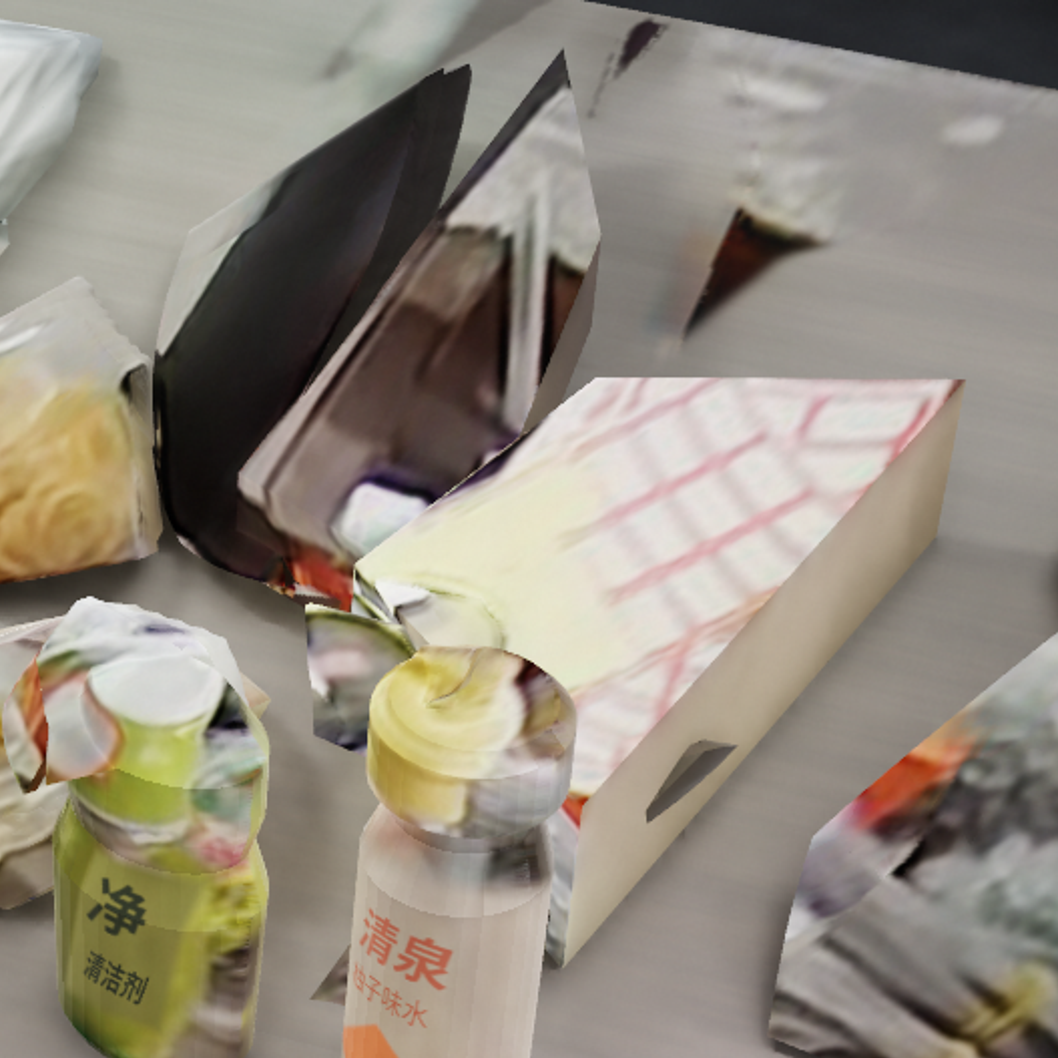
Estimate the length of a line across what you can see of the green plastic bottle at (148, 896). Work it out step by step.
True size ≈ 7.6 cm
Endpoints: (54, 896), (268, 896)
Size in the image = 268 - 54 = 214 px
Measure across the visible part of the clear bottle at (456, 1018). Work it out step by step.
True size ≈ 6.2 cm
Endpoints: (345, 1006), (533, 1027)
Size in the image = √((533 - 345)² + (1027 - 1006)²) = 189 px
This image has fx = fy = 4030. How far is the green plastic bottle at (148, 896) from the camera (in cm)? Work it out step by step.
Depth = focal length × true size / size in the image = 4030 × 7.6 / 214 = 143.1 cm
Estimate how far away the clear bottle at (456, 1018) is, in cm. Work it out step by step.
Depth = focal length × true size / size in the image = 4030 × 6.2 / 189 = 132.2 cm
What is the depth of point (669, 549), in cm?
150.5
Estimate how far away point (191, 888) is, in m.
1.345
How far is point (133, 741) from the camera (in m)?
1.318
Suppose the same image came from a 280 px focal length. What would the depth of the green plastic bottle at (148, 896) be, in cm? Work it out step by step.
Depth = focal length × true size / size in the image = 280 × 7.6 / 214 = 9.9 cm
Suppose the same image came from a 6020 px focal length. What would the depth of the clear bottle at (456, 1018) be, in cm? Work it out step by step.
Depth = focal length × true size / size in the image = 6020 × 6.2 / 189 = 197.5 cm
